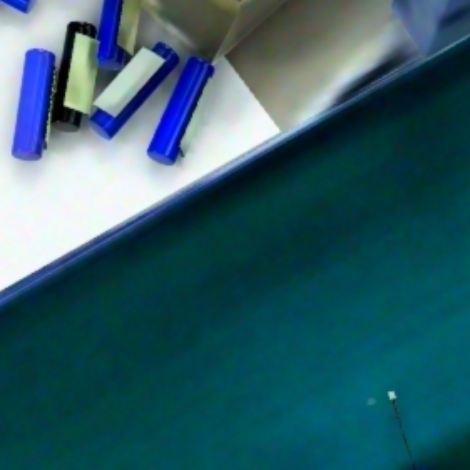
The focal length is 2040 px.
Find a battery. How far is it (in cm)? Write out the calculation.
Location: (79, 74)
Edge pixels: (67, 131), (85, 21)
Size in the image = √((85 - 67)² + (131 - 21)²) = 111 px
Actual size ≈ 7.0 cm
Depth = focal length × actual size / size in the image = 2040 × 7.0 / 111 = 128.6 cm
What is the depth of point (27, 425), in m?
1.190
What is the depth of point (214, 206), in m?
1.243
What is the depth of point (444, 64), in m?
1.284
